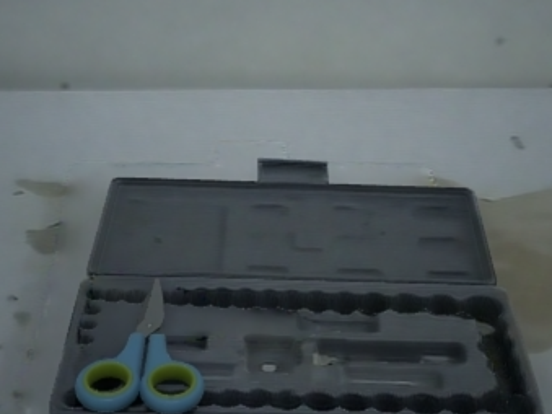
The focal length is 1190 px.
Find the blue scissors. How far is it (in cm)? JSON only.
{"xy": [157, 346], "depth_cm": 61.5}
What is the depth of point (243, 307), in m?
0.685
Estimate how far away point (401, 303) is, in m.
0.691
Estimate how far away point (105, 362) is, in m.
0.599
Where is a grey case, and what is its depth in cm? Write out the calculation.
Location: (276, 279)
Endpoints: (75, 300), (516, 314)
Size in the image = sqrt((516 - 75)**2 + (314 - 300)**2) = 441 px
Real size ~ 24.9 cm
Depth = focal length * real size / size in the image = 1190 * 24.9 / 441 = 67.2 cm
